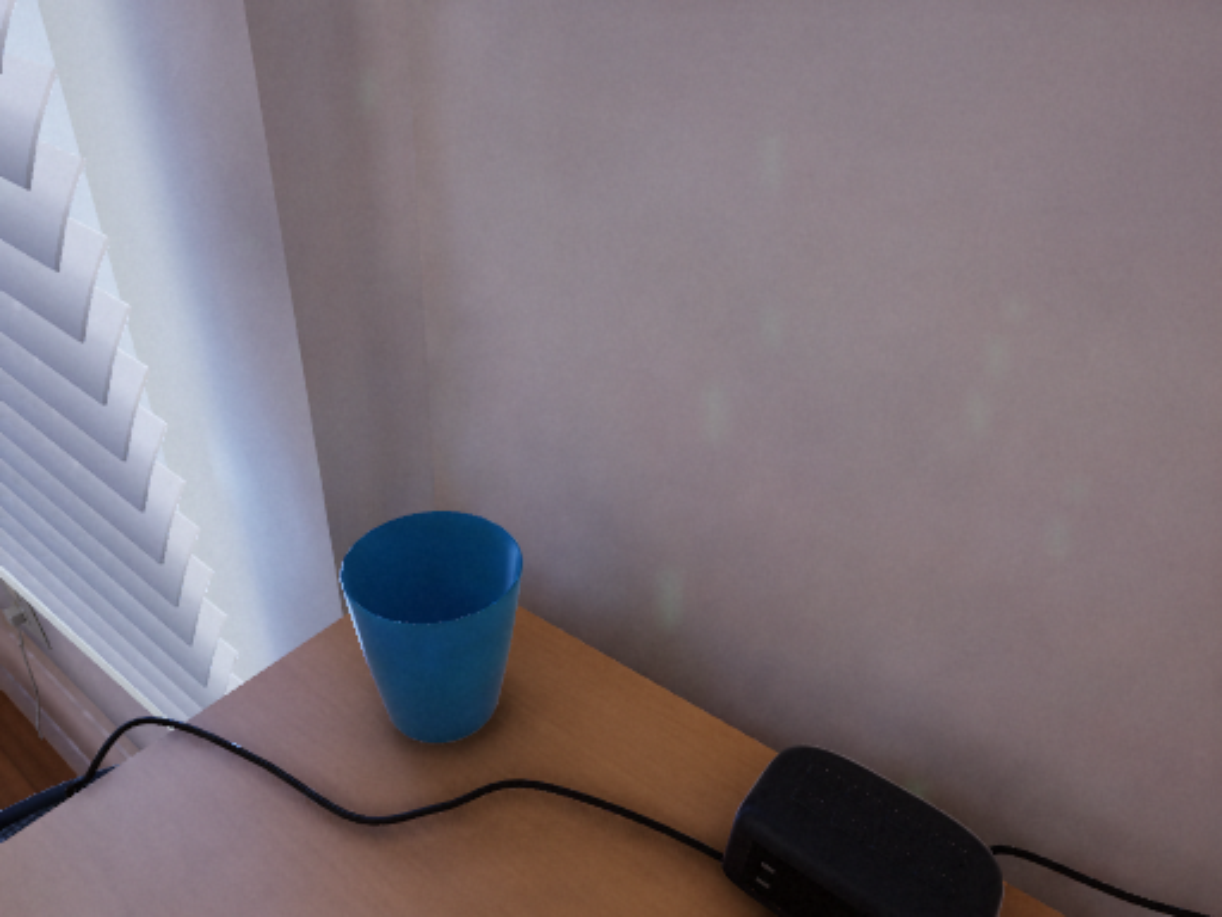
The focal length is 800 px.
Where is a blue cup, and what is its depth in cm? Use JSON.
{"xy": [416, 571], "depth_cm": 38.0}
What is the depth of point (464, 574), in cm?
38.4
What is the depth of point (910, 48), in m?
0.26
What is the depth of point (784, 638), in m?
0.39
